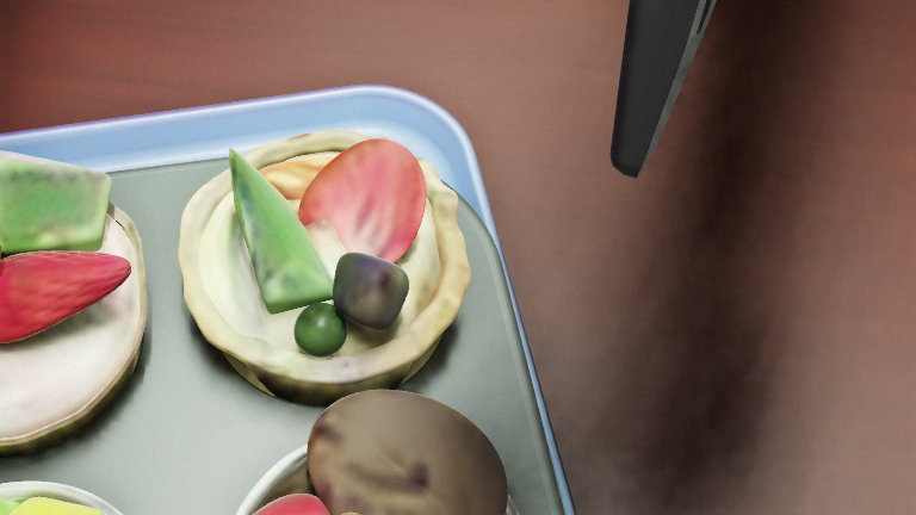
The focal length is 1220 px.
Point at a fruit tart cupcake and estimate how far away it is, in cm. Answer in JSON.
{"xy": [276, 247], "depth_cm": 29.2}
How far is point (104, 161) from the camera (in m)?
0.383
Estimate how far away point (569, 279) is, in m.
0.376
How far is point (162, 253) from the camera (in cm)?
33.8
